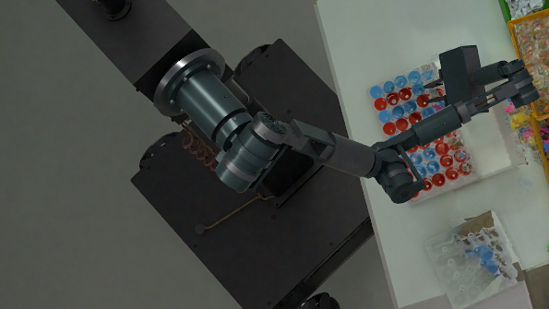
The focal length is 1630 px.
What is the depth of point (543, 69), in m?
3.629
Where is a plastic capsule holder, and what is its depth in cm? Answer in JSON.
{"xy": [459, 183], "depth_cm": 363.7}
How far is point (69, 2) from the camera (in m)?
3.259
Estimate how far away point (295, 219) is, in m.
4.228
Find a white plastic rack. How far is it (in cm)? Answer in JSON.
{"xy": [481, 272], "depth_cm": 357.7}
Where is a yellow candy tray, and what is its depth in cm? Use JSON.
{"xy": [540, 116], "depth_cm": 358.2}
